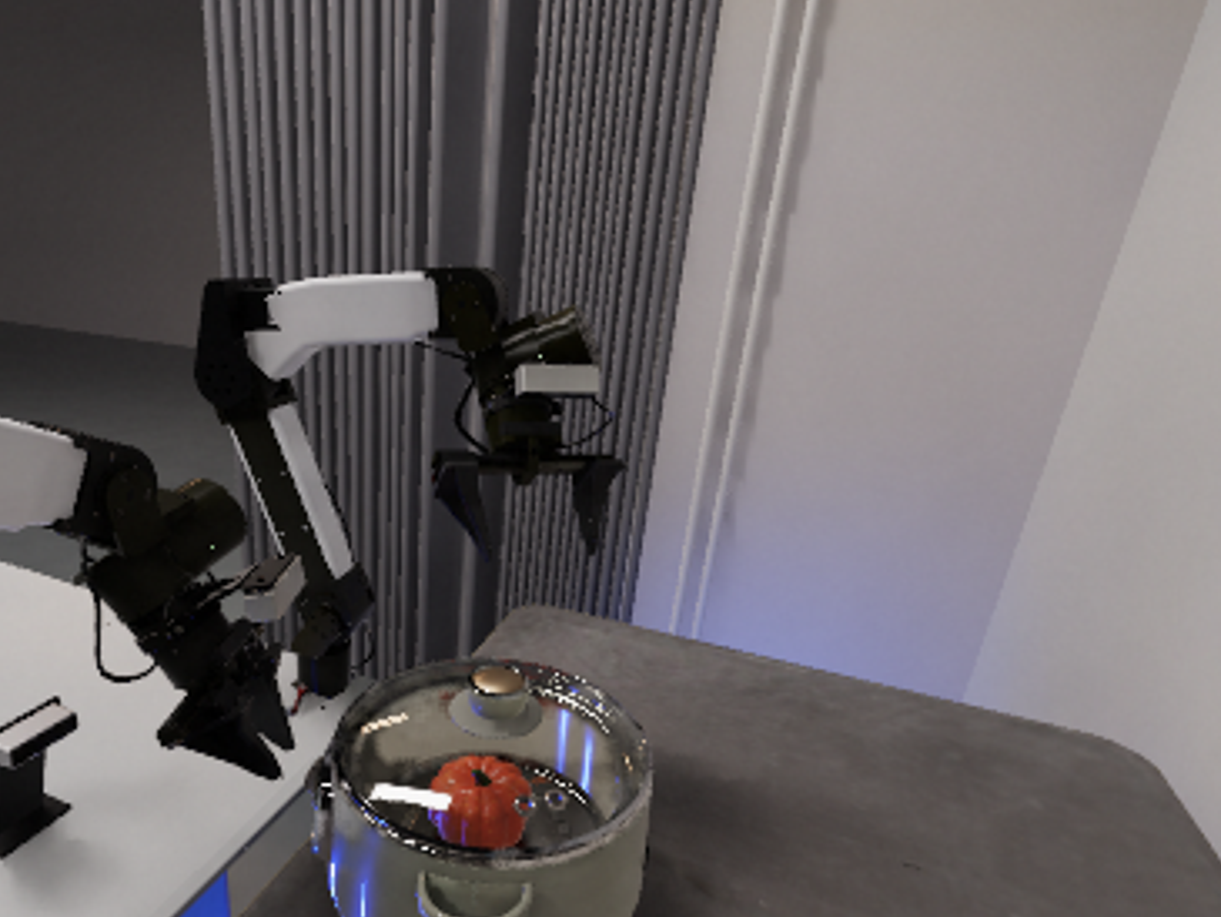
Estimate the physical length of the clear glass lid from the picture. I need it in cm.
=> 22.8 centimetres
